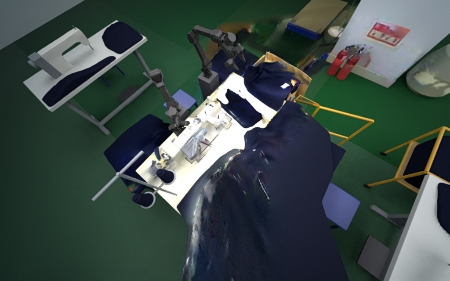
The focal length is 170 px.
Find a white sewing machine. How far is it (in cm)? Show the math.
Position in the image: (186, 140)
Edges: (172, 159), (221, 106)
Size in pixels = √((221 − 172)² + (159 − 106)²) = 72 px
Actual size ≈ 49.7 cm
Depth = focal length × actual size / size in pixels = 170 × 49.7 / 72 = 117.3 cm
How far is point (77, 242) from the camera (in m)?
1.750
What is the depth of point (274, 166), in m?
1.095
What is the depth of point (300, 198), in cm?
103.8
